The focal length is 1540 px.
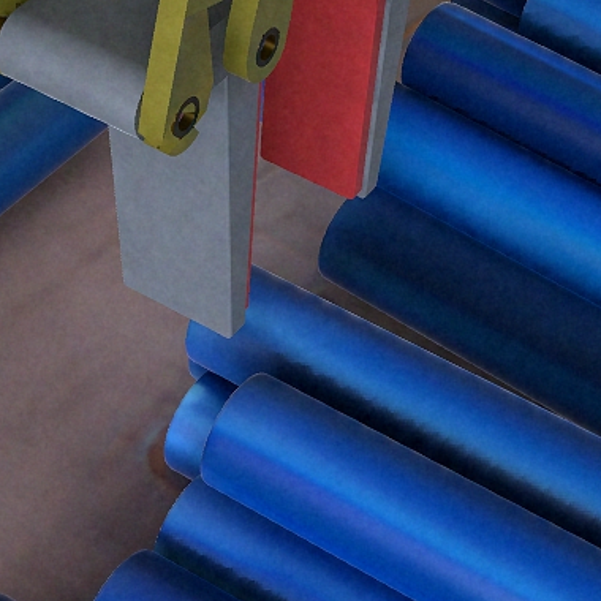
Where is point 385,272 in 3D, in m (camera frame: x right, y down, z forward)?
(0.019, -0.006, 0.338)

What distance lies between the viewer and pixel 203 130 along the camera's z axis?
0.764 ft

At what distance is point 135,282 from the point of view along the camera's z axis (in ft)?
0.892

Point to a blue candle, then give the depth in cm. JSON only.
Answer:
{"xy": [394, 540], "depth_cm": 26.3}

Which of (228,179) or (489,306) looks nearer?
(228,179)

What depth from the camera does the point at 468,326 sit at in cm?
32.9

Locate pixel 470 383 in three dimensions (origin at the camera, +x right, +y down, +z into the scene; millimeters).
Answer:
(31, 15, 284)

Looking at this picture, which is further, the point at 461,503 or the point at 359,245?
the point at 359,245

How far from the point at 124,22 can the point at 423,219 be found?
0.141 m

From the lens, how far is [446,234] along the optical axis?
338mm

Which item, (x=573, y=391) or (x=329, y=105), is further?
(x=573, y=391)

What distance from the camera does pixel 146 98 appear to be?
20.2cm

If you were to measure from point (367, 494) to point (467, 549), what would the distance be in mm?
20

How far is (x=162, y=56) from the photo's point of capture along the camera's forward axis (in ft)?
0.649

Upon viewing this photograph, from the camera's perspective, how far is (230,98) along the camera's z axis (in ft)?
0.742

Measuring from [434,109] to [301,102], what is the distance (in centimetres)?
6.9

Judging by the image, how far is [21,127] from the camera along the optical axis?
35.8 cm

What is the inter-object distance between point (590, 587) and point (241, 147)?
0.304 feet
